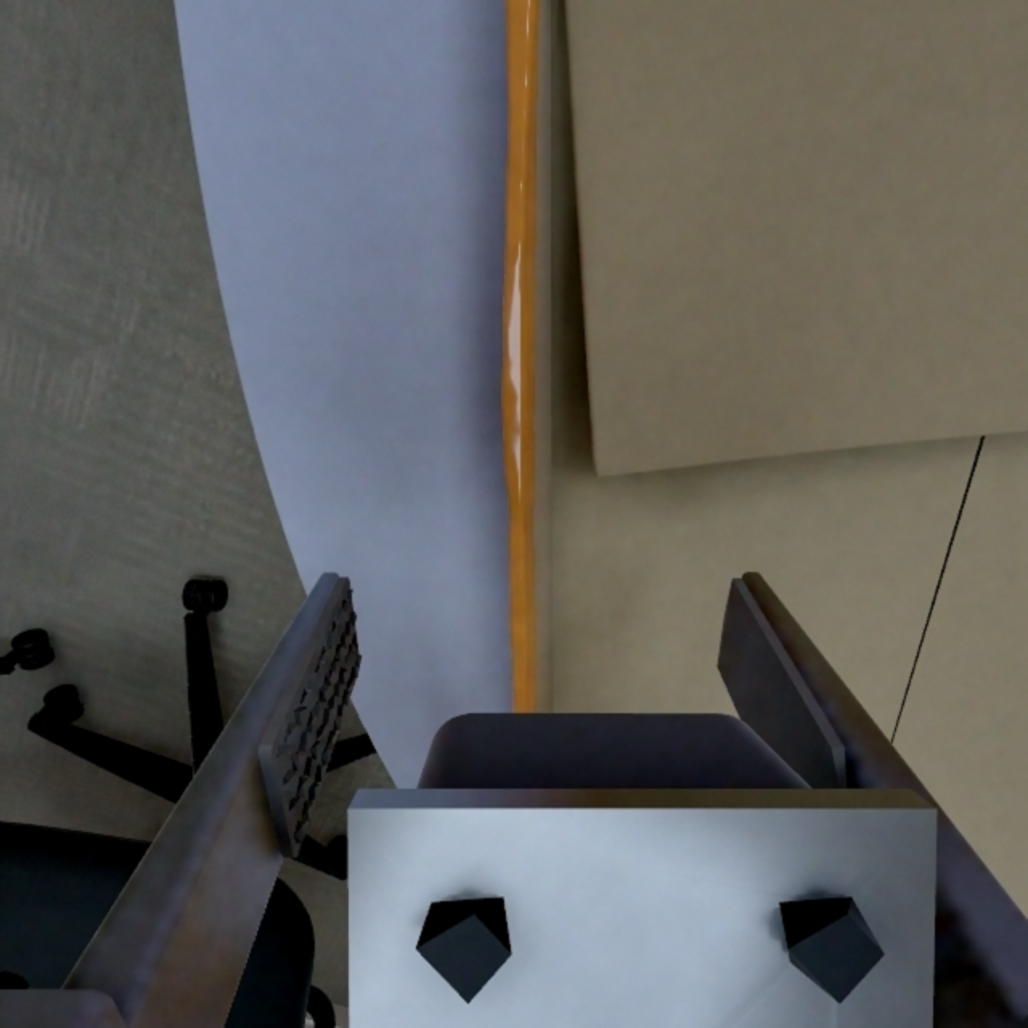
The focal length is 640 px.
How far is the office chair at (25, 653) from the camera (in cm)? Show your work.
Actual span ≈ 6.5 cm
Edges: (21, 633), (29, 671)
Span in the image = √((29 − 21)² + (671 − 633)²) = 39 px
Depth = focal length × actual span ÷ span in the image = 640 × 6.5 ÷ 39 = 106.7 cm
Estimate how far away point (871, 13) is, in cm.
13.5
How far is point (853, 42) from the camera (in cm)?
13.6
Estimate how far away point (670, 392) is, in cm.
15.6
